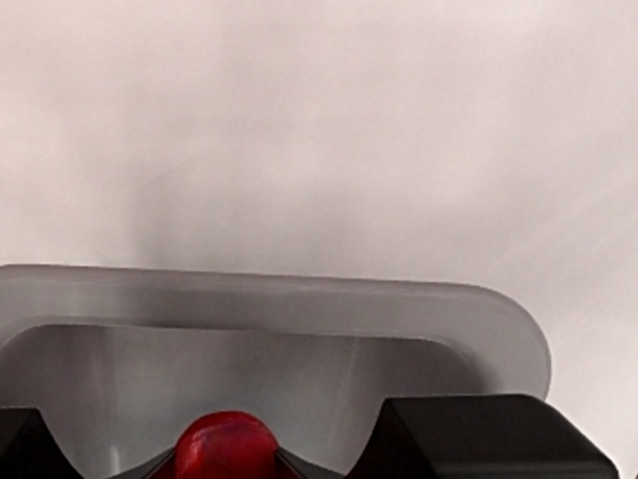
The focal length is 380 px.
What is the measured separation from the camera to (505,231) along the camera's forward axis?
4.37 inches

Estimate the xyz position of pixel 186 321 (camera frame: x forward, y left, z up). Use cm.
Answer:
(9.2, 3.5, -2.2)

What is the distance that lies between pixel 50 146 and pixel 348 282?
0.260 ft

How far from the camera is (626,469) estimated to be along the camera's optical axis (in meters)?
0.15

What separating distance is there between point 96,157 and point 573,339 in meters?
0.14

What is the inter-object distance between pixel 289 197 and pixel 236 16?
1.56 inches

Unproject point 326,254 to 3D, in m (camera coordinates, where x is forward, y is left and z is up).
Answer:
(0.100, 0.000, -0.004)

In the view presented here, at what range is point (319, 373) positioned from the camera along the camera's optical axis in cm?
18.5

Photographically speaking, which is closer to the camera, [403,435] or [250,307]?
[403,435]

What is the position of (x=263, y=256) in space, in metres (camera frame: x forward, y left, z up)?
(0.096, 0.016, -0.005)

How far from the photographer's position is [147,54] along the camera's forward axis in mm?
76

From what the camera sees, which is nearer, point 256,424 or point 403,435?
point 403,435

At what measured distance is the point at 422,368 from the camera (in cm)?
15.4

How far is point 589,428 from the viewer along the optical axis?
140mm

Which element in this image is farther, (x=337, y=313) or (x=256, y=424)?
(x=256, y=424)

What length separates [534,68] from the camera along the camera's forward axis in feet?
0.33

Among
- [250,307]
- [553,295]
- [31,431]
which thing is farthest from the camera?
[553,295]

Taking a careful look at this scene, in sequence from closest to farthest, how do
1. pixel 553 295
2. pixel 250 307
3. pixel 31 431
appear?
1. pixel 31 431
2. pixel 250 307
3. pixel 553 295

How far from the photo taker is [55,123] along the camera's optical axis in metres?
0.07

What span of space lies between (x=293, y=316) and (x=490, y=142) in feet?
0.20

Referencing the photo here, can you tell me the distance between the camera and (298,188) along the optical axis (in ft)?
0.31

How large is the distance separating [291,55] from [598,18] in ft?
0.21

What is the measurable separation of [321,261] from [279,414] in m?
0.12
